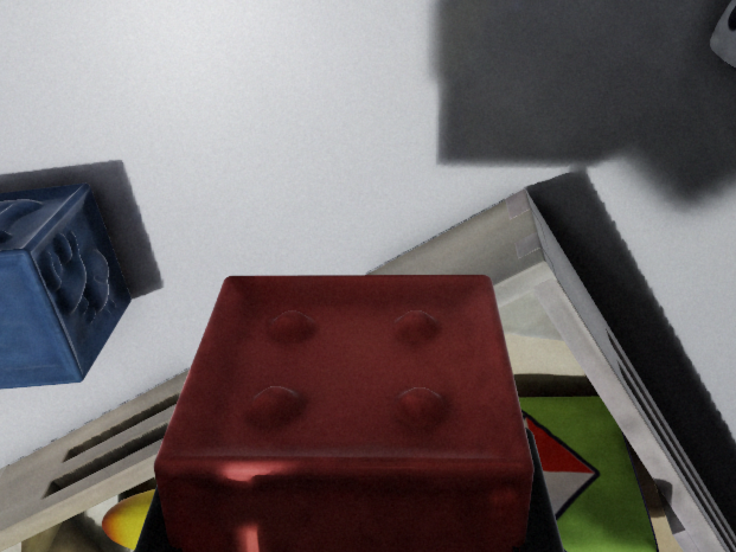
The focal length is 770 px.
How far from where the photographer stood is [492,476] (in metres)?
0.108

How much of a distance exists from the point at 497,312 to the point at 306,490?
49 mm

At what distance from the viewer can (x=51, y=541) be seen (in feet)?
1.216

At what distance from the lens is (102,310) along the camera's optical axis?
0.297 m

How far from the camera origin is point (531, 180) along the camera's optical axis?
0.919ft

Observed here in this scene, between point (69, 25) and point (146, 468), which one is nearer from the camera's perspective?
point (69, 25)

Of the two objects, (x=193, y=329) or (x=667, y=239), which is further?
(x=193, y=329)

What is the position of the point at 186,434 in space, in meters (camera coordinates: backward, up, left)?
(-0.115, -0.023, 0.027)

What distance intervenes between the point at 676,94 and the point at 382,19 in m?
0.104

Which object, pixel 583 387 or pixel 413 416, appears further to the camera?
pixel 583 387

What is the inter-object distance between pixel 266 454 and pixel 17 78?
21.7 centimetres

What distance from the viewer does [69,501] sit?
305 mm

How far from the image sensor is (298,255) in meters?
0.303

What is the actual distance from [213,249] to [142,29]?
87 mm

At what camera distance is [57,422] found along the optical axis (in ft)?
1.171

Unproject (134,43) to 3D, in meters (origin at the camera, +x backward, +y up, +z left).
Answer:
(-0.263, 0.080, 0.080)

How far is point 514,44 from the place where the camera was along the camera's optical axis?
0.836 ft
